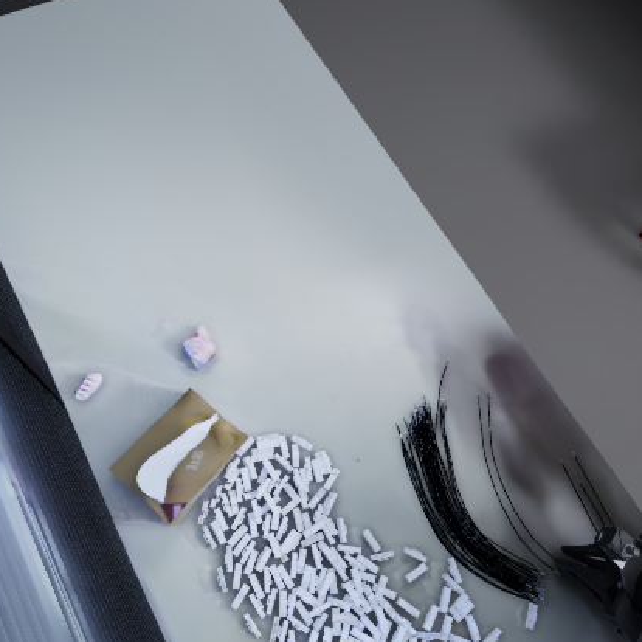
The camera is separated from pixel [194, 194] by 90.8 centimeters.
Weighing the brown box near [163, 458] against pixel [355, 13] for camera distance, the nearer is the brown box near [163, 458].
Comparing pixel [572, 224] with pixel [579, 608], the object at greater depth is pixel [572, 224].
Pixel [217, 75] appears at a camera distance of 99.6 centimeters.
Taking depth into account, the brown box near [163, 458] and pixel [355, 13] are 189.6 centimeters apart.
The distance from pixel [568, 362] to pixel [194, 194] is 124.0 centimeters.
